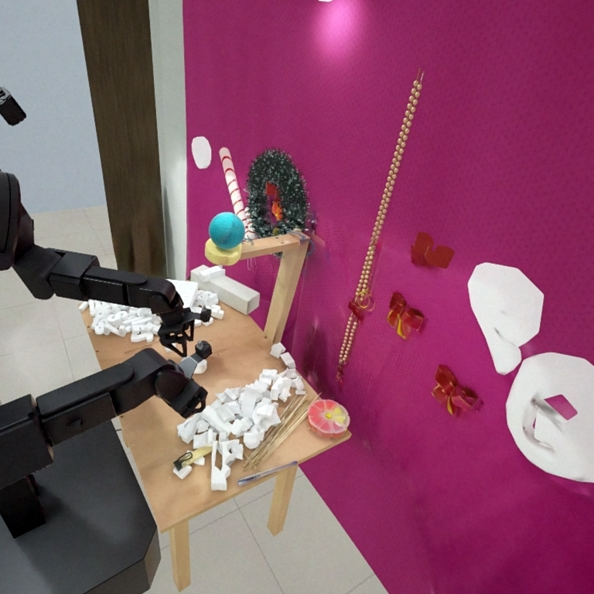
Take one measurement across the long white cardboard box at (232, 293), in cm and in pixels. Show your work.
Physical size ≈ 28.0 cm
Endpoints: (190, 272), (258, 306)
Size in pixels = √((258 - 190)² + (306 - 272)²) = 76 px
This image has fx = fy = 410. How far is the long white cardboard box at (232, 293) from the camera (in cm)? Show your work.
Distance = focal length × physical size / size in pixels = 410 × 28.0 / 76 = 151.1 cm
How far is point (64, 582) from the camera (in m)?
1.04
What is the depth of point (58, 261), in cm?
103.6
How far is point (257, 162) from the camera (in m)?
1.22
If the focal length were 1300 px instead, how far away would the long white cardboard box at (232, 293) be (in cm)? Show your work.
Distance = focal length × physical size / size in pixels = 1300 × 28.0 / 76 = 478.9 cm
